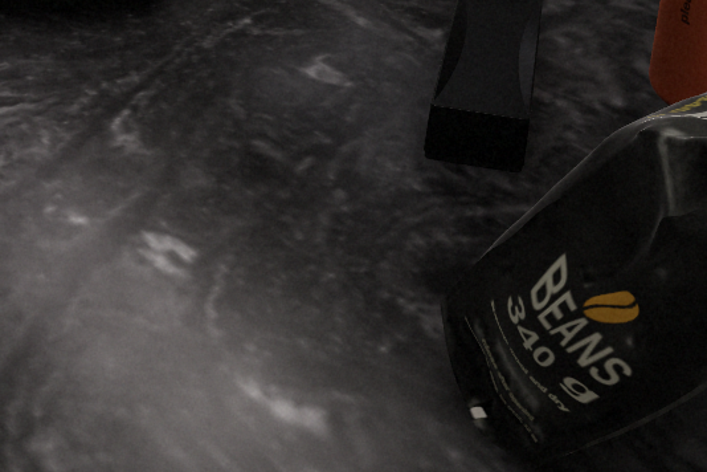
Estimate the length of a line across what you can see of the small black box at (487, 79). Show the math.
Actual size ≈ 4.3 cm
Opposite edges: (438, 72), (533, 86)
Size in pixels = √((533 − 438)² + (86 − 72)²) = 96 px
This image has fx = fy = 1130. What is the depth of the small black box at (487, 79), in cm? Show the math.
Depth = focal length × actual size / size in pixels = 1130 × 4.3 / 96 = 50.6 cm
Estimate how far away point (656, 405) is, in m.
0.308
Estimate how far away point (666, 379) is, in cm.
29.9
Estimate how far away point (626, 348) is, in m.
0.303
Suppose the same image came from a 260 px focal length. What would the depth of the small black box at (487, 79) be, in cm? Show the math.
Depth = focal length × actual size / size in pixels = 260 × 4.3 / 96 = 11.6 cm
